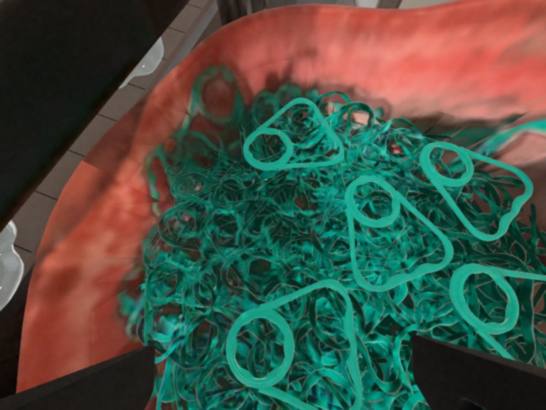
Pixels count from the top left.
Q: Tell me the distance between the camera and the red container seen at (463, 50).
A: about 121 millimeters
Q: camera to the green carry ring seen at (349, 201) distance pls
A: about 111 millimeters
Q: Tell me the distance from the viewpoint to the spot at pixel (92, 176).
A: about 140 millimeters
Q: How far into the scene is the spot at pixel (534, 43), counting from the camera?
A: about 101 millimeters
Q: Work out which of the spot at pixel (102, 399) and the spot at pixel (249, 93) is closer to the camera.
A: the spot at pixel (102, 399)
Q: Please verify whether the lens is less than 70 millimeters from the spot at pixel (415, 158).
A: no
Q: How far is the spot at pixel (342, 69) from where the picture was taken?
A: about 160 millimeters
